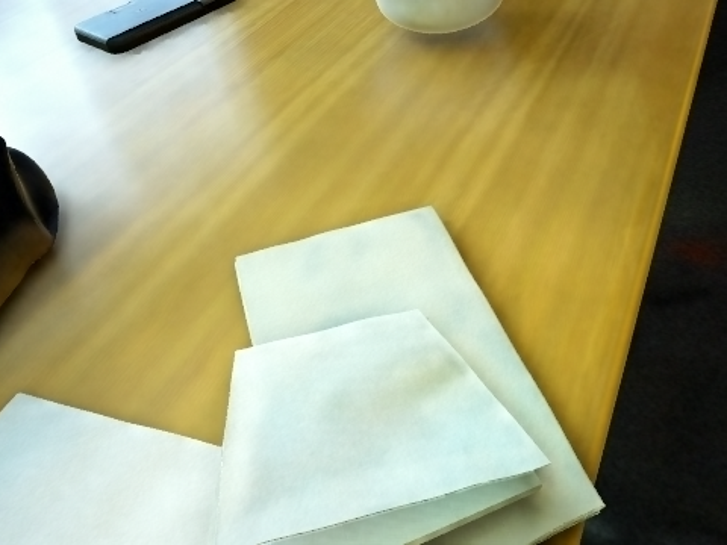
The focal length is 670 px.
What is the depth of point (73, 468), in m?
0.277
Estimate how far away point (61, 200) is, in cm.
43.3
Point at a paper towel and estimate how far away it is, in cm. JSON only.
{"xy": [317, 468], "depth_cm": 22.0}
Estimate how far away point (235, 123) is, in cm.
48.6
